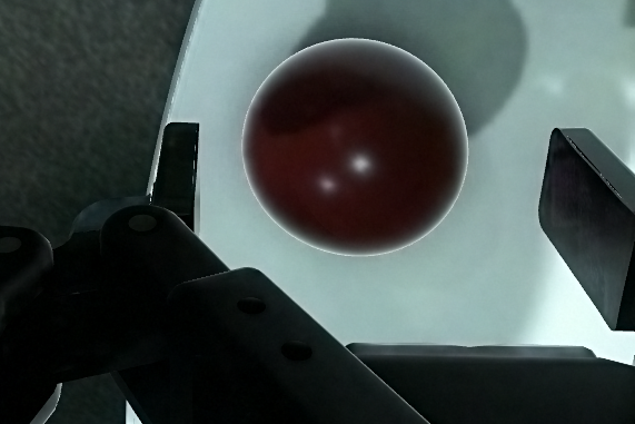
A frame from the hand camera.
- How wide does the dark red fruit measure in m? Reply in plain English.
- The dark red fruit is approximately 0.051 meters in width.
